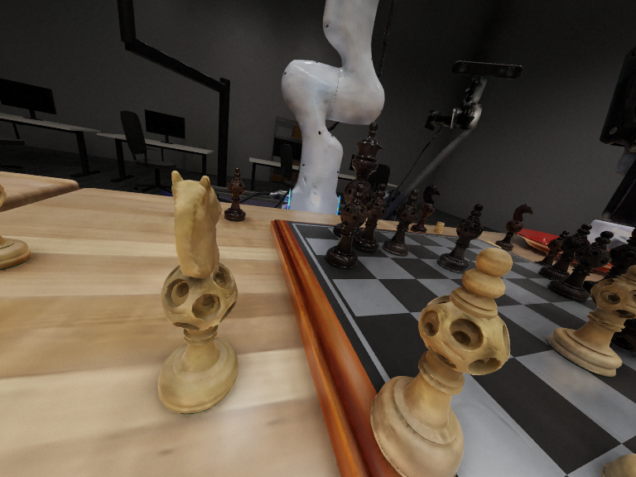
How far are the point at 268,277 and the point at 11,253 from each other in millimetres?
160

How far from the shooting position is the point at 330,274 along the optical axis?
168 millimetres

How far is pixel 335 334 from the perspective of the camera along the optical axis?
11.3 centimetres

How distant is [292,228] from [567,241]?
0.30 m

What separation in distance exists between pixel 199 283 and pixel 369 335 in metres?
0.09

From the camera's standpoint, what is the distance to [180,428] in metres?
0.08

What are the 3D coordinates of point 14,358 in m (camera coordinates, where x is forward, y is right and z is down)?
(0.092, -0.127, 0.050)

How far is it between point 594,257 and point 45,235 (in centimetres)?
47.4

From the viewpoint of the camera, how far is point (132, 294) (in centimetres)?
13.8

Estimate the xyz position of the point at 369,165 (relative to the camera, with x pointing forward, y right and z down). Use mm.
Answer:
(222, 52, -74)

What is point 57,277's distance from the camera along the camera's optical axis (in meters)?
0.14

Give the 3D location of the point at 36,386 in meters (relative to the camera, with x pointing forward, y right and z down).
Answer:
(0.085, -0.108, 0.057)

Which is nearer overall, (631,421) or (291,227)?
(631,421)

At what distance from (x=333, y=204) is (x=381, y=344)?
21.09 inches

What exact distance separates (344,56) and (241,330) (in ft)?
1.98

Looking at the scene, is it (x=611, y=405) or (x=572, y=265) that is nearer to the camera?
(x=611, y=405)

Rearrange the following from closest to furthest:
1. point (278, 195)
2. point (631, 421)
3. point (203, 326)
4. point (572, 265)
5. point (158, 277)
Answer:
point (203, 326) → point (631, 421) → point (158, 277) → point (572, 265) → point (278, 195)

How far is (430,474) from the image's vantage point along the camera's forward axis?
2.43 inches

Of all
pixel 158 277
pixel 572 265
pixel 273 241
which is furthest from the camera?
pixel 572 265

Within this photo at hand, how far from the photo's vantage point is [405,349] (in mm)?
112

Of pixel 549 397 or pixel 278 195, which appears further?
pixel 278 195

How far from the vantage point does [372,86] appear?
1.649 feet

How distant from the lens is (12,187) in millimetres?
256
